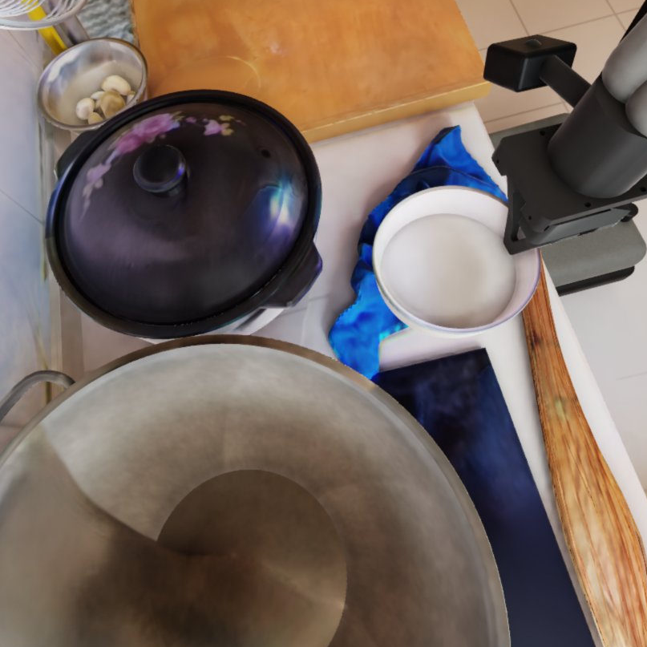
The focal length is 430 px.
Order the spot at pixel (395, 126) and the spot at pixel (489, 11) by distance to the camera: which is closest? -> That would be the spot at pixel (395, 126).
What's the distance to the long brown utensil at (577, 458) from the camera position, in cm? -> About 40 centimeters from the camera.
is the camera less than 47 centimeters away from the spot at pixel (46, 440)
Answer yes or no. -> yes
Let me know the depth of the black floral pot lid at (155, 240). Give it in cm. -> 38 centimeters or so.
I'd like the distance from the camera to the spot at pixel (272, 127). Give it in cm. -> Looks like 45 centimeters.
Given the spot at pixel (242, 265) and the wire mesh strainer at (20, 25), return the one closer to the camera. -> the wire mesh strainer at (20, 25)
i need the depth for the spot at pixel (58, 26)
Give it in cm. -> 57 centimeters, roughly.
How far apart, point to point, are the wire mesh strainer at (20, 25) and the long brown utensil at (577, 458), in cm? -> Somewhere around 53 centimeters.
